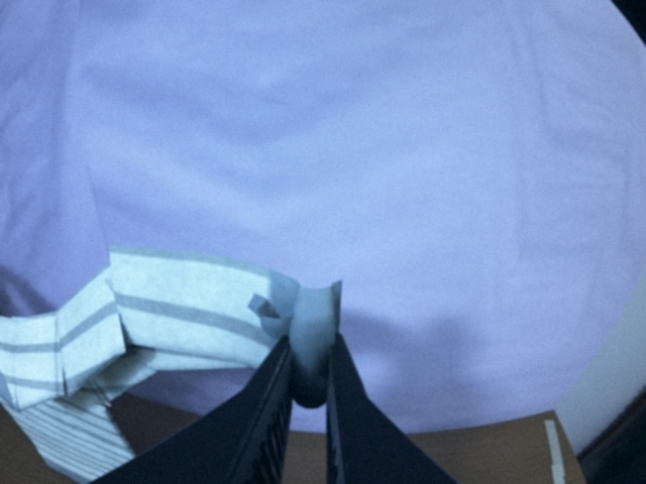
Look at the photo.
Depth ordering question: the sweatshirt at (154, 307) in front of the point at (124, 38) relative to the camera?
yes

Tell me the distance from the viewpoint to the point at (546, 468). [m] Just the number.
0.300

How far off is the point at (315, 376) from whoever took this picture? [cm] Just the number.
7.1

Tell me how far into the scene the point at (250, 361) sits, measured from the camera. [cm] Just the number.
10.2

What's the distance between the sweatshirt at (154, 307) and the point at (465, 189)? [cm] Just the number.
25.4

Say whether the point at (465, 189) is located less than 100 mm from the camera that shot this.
no

